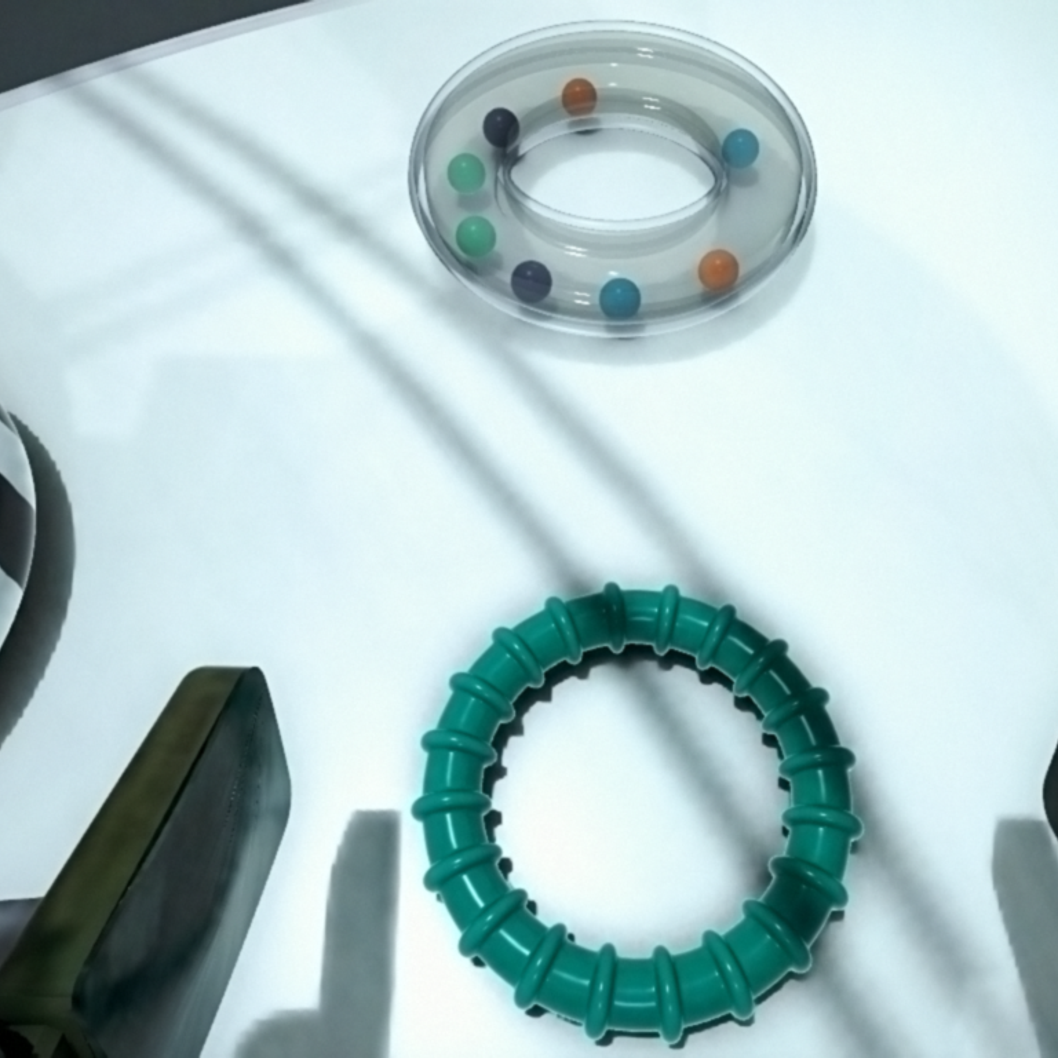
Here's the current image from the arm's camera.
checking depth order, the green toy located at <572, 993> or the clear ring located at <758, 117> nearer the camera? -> The green toy
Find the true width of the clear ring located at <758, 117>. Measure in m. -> 0.079 m
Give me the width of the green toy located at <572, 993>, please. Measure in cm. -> 6.1 cm
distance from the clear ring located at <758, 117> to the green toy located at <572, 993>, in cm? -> 15.8 cm
